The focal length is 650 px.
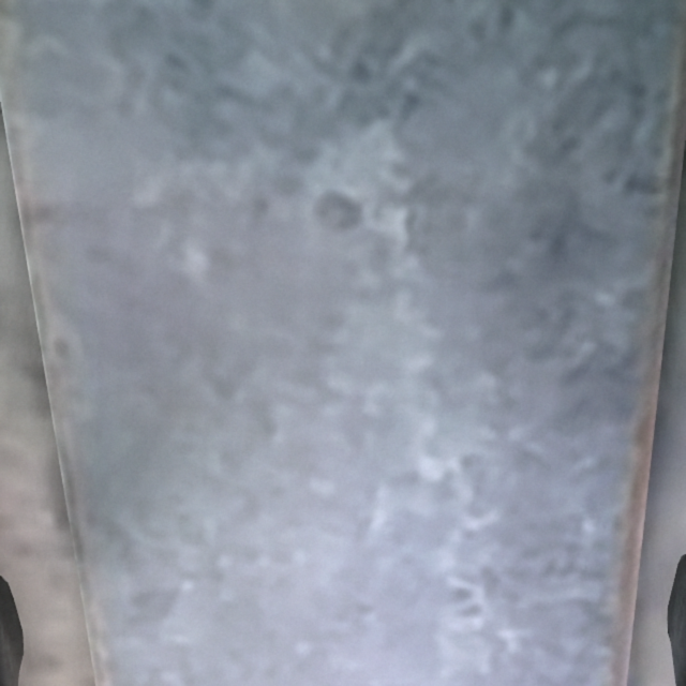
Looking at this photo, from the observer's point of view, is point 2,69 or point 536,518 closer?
point 2,69

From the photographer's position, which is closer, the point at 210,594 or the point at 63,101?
the point at 63,101

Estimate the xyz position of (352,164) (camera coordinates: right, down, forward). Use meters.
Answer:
(0.001, -0.024, 0.089)

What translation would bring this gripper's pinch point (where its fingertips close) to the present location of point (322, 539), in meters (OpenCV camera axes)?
(-0.003, -0.007, 0.010)

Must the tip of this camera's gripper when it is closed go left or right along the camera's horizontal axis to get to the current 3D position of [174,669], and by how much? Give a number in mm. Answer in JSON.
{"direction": "left", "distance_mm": 28}

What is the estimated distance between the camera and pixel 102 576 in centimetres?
10.4

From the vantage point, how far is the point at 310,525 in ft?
0.339

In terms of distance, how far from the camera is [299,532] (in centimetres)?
10.4

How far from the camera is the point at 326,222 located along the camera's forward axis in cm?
9.1

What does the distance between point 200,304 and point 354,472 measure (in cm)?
3.5

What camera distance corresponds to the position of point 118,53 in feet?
0.277

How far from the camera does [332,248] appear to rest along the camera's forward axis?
0.092 m

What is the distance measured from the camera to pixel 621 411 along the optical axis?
0.100m

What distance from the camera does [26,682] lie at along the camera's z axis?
0.121 meters

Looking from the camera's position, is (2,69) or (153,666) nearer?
(2,69)

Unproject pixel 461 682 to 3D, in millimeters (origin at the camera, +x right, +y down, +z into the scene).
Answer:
(20, 59, 112)

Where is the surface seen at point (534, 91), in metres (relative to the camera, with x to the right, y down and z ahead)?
(0.026, -0.034, 0.087)

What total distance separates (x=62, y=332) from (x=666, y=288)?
0.088 m

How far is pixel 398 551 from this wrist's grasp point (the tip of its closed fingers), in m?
0.015

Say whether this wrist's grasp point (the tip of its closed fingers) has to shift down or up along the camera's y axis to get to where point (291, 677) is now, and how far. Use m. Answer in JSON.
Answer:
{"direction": "down", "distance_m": 0.019}

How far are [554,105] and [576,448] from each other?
0.051 meters

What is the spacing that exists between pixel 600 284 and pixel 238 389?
0.055 meters

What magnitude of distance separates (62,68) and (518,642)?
4.42 inches

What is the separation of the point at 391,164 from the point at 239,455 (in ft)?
0.159

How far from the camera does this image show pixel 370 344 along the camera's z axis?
0.096 m
